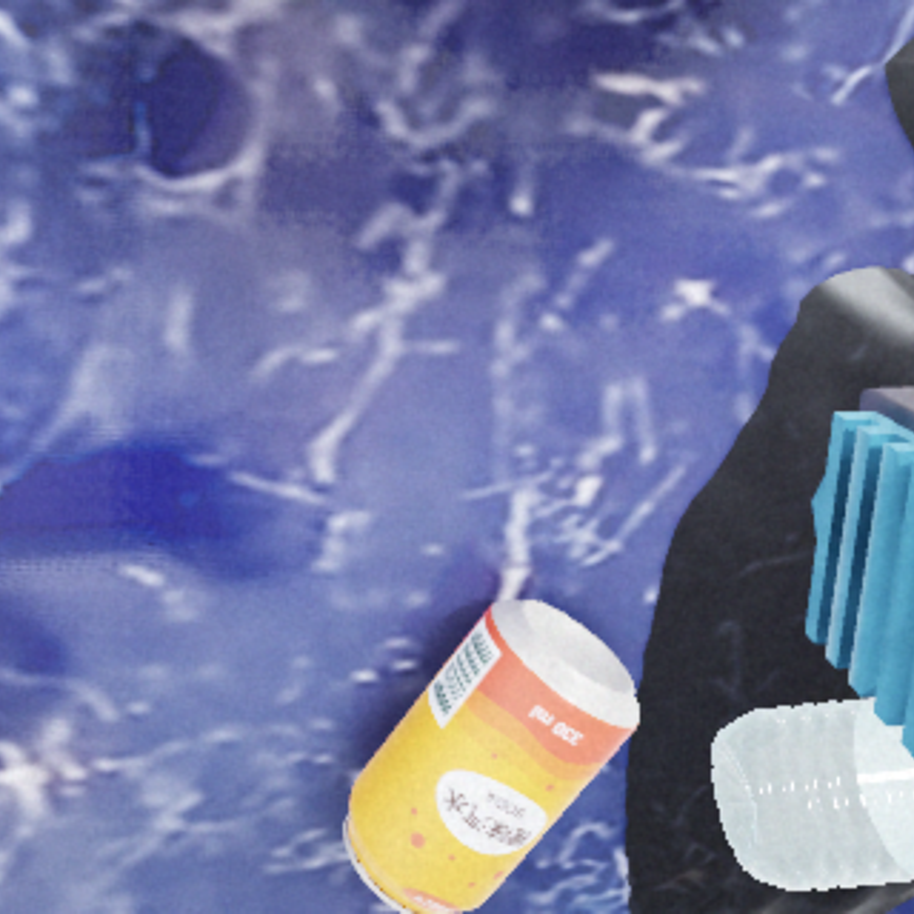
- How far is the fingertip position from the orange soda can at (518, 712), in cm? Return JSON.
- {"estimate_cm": 25.9}
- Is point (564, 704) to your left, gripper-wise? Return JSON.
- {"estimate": false}
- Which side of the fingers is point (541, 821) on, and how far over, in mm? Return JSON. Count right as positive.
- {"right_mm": 60}
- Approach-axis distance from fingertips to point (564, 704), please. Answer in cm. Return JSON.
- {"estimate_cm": 19.9}
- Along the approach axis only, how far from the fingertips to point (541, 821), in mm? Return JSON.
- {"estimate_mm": 203}
